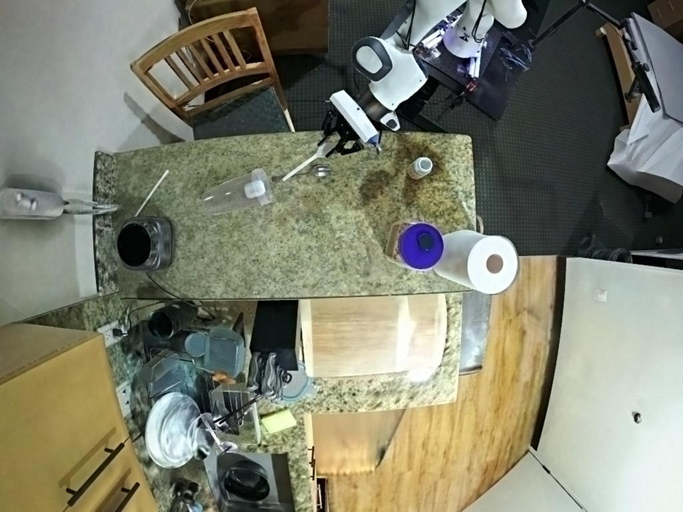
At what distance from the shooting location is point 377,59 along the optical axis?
0.62m

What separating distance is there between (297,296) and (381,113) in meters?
0.56

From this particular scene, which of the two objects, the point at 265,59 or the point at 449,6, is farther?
the point at 265,59

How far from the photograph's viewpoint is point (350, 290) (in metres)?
0.96

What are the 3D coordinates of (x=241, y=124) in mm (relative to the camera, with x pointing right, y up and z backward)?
(-410, 538, -1218)

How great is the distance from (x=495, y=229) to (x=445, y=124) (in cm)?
75.2

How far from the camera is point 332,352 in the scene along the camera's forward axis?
106.0 centimetres

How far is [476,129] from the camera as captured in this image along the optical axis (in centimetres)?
190.3

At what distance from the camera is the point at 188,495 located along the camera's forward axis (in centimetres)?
100.5

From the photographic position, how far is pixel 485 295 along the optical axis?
4.253ft

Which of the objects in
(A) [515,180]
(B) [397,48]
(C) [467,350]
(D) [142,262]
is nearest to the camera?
(B) [397,48]

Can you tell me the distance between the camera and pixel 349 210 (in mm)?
941

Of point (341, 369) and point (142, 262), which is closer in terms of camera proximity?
point (142, 262)

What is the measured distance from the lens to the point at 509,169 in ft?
6.33

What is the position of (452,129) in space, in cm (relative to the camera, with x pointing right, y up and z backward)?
(70.9, 81.1, -189.7)

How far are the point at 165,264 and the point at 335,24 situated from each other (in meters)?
1.90

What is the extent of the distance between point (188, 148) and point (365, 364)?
0.91m

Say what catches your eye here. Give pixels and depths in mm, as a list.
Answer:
- dark grey appliance [146,235]: 816 mm
- tall clear plastic container [225,202]: 845 mm
- knife block [278,351]: 862 mm
- wooden chair [251,104]: 1223 mm
